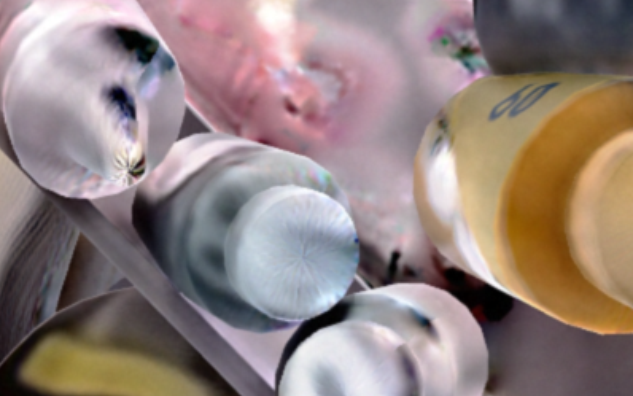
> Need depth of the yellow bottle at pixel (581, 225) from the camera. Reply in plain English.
Roughly 25.7 centimeters from the viewpoint.
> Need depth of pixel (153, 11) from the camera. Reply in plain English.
Roughly 36.4 centimeters from the viewpoint.
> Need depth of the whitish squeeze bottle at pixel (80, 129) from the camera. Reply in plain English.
Roughly 28.0 centimeters from the viewpoint.
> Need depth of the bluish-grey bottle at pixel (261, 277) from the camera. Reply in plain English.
Roughly 27.7 centimeters from the viewpoint.
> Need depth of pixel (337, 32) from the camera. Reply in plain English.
Roughly 36.6 centimeters from the viewpoint.
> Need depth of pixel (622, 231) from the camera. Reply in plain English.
Roughly 25.2 centimeters from the viewpoint.
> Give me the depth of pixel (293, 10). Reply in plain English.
About 36.5 centimeters.
